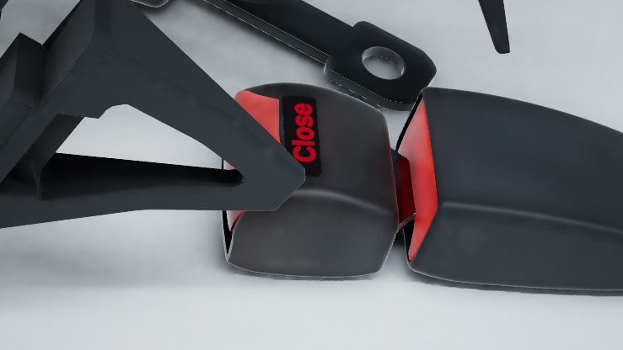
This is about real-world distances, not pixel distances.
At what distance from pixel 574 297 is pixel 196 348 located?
0.366 feet

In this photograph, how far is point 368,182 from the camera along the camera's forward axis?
1.335ft

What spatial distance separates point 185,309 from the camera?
0.400 m

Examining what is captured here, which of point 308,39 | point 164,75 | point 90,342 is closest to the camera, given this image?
point 164,75

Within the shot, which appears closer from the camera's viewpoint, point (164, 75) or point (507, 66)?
point (164, 75)

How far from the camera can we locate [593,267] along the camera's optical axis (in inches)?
16.60

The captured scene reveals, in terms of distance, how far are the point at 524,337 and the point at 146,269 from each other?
0.105 metres

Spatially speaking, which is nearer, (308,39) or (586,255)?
(586,255)

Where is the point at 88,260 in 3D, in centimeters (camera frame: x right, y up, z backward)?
(-5.9, -2.3, -40.5)

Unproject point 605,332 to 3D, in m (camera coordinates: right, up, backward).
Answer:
(0.082, -0.044, -0.425)

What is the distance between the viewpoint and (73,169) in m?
0.353

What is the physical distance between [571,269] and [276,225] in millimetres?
85

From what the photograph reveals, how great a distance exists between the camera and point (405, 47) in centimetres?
48.4

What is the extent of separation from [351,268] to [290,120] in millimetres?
44

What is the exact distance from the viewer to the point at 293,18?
0.479 meters

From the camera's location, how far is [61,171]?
352 mm

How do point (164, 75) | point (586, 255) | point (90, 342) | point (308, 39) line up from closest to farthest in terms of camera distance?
1. point (164, 75)
2. point (90, 342)
3. point (586, 255)
4. point (308, 39)

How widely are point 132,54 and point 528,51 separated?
0.720ft

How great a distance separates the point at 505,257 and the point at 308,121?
6.5cm

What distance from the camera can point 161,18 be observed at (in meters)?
0.478

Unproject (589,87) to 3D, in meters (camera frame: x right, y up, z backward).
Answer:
(0.091, 0.028, -0.497)

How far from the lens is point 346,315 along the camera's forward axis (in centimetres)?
41.0
